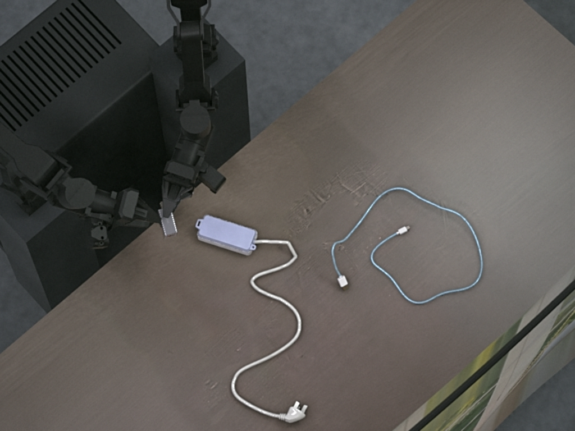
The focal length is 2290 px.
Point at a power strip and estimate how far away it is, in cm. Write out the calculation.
Pixel: (234, 232)
Opposite edges: (222, 247), (230, 222)
Apparent size = √((230 - 222)² + (247 - 222)²) = 26 px
Physical size ≈ 5.3 cm
Depth = focal length · physical size / apparent size = 2290 · 5.3 / 26 = 466.8 cm
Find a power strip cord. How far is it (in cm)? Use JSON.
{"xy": [254, 286], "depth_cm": 450.4}
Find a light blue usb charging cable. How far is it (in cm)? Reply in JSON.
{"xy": [342, 284], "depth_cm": 449.3}
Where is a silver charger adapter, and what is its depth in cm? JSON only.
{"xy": [171, 228], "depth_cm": 437.9}
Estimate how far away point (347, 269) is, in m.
4.521
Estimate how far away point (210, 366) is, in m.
4.460
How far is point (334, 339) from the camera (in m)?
4.476
